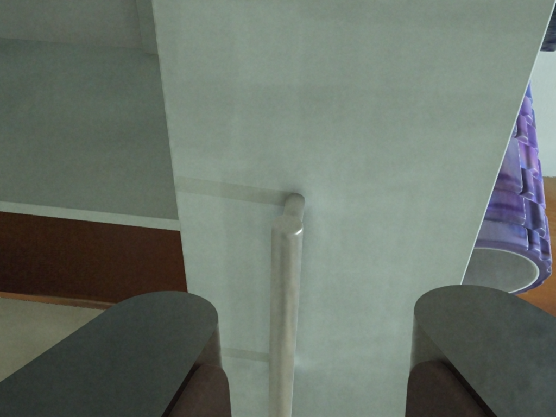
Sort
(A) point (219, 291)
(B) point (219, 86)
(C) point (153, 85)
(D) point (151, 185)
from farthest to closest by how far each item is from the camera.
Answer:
1. (C) point (153, 85)
2. (D) point (151, 185)
3. (A) point (219, 291)
4. (B) point (219, 86)

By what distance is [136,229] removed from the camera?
0.901 m

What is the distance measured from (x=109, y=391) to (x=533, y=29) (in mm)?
140

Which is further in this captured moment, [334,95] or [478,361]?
[334,95]

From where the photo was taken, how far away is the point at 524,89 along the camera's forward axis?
0.160m

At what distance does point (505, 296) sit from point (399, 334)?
14.7 centimetres

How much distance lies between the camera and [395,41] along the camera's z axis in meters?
0.156

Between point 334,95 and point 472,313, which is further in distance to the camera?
point 334,95

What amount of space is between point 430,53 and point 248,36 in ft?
0.173

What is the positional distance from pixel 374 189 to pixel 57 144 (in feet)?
2.060

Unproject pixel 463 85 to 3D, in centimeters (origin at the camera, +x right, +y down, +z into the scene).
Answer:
(5.5, -3.6, 16.2)

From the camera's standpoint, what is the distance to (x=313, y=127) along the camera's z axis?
17.8cm

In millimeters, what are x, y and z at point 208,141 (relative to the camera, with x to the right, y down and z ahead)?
(-24, -23, 187)

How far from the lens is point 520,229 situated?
463 millimetres

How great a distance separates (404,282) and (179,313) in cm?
14.0

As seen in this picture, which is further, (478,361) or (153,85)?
(153,85)

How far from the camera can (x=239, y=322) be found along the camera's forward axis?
0.806ft

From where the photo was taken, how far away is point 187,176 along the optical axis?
198 millimetres

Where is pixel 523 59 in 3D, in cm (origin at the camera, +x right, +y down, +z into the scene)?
(6.9, -4.2, 15.5)

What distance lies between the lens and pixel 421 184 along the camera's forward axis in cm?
18.6

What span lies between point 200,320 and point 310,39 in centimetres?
9.9

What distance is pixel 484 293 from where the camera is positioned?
0.315 ft

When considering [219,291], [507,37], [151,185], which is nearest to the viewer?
[507,37]
